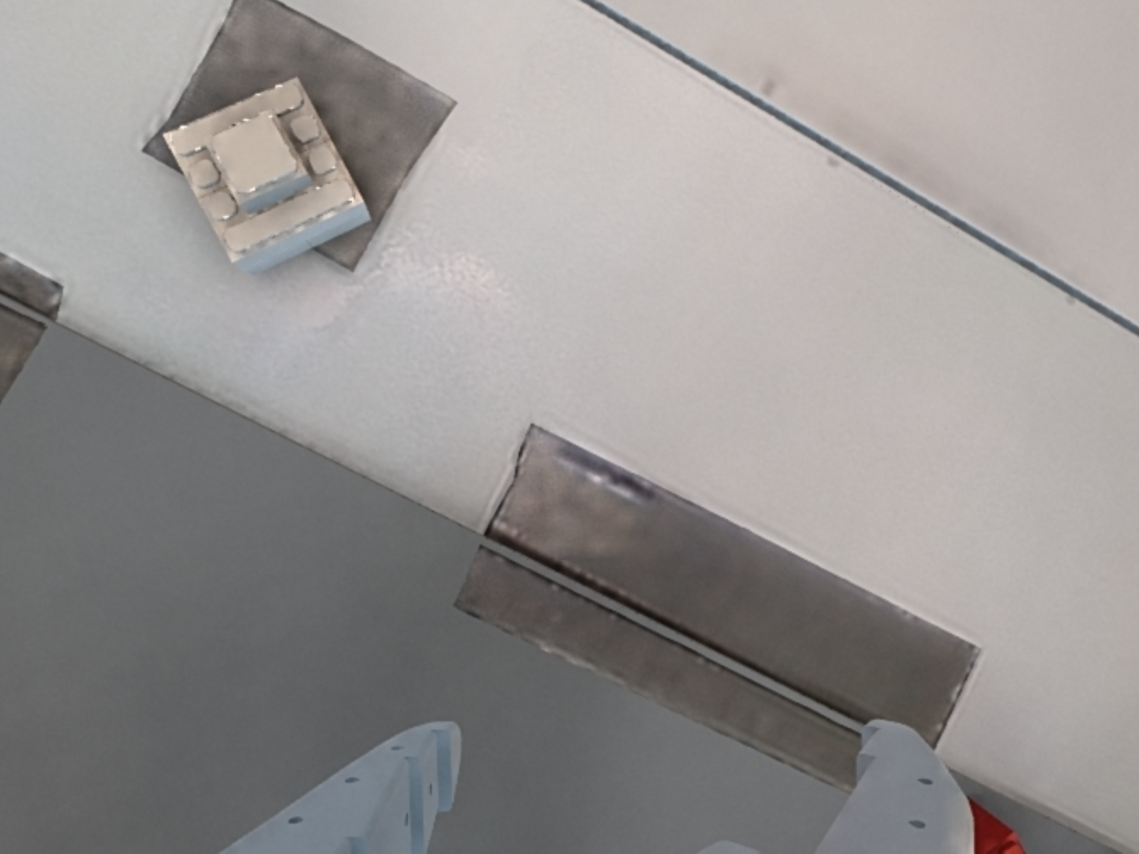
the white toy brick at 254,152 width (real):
3.1 centimeters
